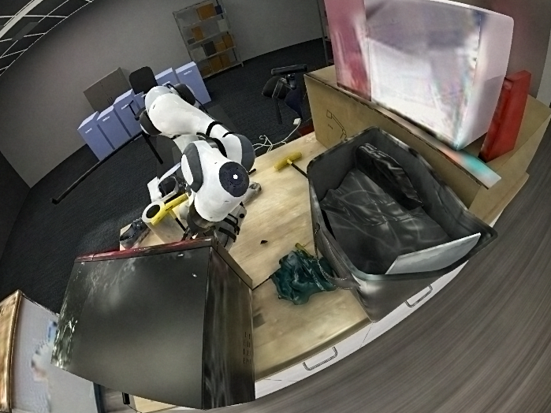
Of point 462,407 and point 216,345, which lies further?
point 462,407

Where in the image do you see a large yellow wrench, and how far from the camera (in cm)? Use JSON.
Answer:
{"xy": [161, 213], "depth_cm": 62.8}

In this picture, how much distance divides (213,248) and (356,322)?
0.404 metres

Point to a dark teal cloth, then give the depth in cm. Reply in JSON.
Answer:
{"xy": [296, 284], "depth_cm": 61.6}

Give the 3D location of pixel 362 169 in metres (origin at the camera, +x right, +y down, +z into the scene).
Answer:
(0.208, -0.088, 0.569)

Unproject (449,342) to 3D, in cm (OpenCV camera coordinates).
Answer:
(102.5, 80.3, 106.6)

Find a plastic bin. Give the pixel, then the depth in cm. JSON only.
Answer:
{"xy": [403, 72], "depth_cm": 43.3}

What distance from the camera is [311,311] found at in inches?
24.41

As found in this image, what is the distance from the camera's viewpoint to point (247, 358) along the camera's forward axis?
0.509 metres

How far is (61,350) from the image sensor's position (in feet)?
1.239

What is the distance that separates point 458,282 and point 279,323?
1.367m

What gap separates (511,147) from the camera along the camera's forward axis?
38.5 centimetres

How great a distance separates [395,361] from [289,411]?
0.654 meters

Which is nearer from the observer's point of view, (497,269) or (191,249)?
(191,249)

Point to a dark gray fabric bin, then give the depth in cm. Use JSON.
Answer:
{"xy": [374, 241], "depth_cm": 51.6}

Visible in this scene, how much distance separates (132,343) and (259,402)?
1161 millimetres

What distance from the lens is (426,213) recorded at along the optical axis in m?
0.484

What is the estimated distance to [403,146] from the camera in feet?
1.625

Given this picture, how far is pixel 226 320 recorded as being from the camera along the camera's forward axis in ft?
1.512

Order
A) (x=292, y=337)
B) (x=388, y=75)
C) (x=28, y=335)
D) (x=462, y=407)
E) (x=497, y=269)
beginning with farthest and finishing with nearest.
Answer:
(x=497, y=269)
(x=28, y=335)
(x=462, y=407)
(x=292, y=337)
(x=388, y=75)

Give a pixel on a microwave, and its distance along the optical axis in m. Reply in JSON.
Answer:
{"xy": [143, 329], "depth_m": 0.388}

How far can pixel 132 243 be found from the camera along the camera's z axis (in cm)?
90.1

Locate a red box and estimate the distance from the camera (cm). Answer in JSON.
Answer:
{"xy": [509, 129], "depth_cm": 34.3}
